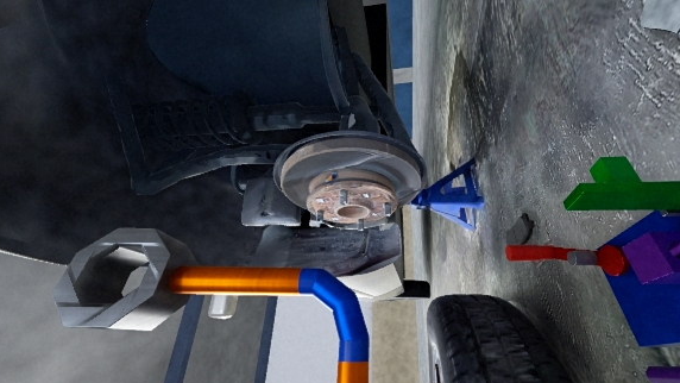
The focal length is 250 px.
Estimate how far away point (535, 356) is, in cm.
35.4
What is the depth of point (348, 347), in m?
0.062
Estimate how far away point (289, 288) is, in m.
0.070
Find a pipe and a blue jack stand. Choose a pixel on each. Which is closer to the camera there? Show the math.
Pipe: at (161, 284), depth ~ 6.7 cm
Blue jack stand: at (441, 199), depth ~ 81.7 cm
Comparison: 6.7 < 81.7
Closer: pipe
